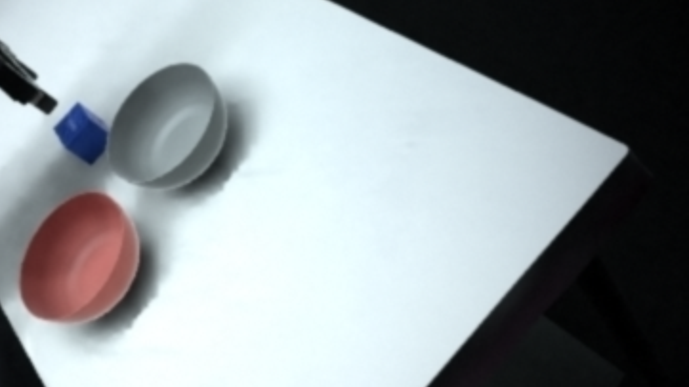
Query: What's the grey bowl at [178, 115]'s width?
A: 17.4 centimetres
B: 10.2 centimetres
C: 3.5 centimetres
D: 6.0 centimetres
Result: A: 17.4 centimetres
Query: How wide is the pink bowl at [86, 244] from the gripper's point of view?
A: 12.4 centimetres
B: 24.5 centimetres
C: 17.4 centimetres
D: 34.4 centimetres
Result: C: 17.4 centimetres
